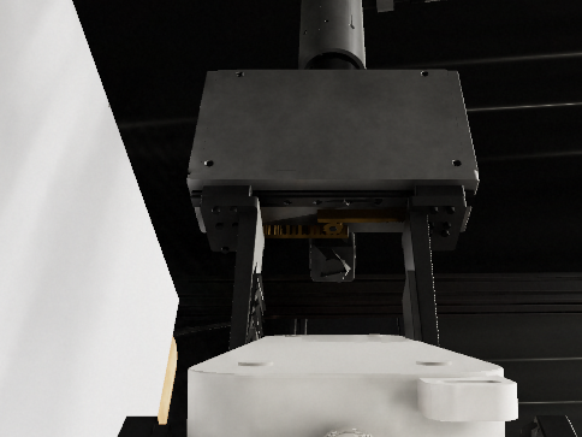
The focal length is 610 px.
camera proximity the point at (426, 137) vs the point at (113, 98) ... point at (426, 137)
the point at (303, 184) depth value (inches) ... 11.7
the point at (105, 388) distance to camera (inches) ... 16.8
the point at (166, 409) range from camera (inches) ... 25.5
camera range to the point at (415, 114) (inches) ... 12.5
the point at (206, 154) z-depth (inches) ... 12.1
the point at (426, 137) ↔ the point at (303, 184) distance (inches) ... 2.7
